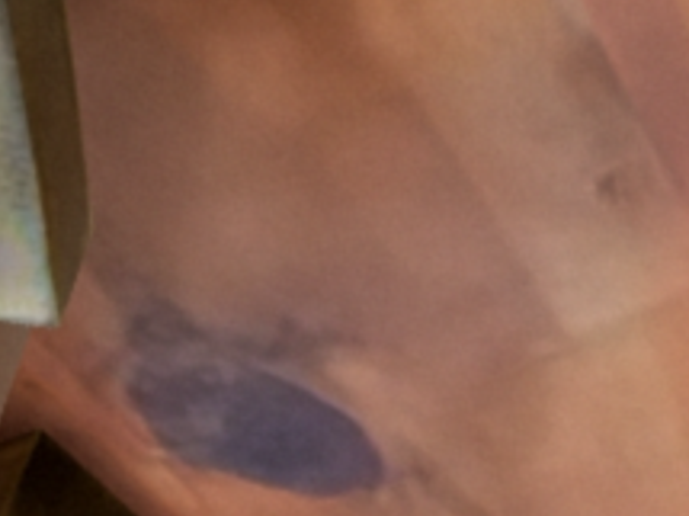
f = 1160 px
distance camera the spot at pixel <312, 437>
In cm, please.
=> 20.9cm.
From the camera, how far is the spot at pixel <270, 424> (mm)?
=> 207mm.
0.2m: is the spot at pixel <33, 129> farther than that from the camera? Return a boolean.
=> False
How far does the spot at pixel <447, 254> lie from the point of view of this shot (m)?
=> 0.178m.
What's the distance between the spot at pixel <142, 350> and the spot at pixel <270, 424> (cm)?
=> 2.7cm.
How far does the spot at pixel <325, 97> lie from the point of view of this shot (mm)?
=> 160mm.
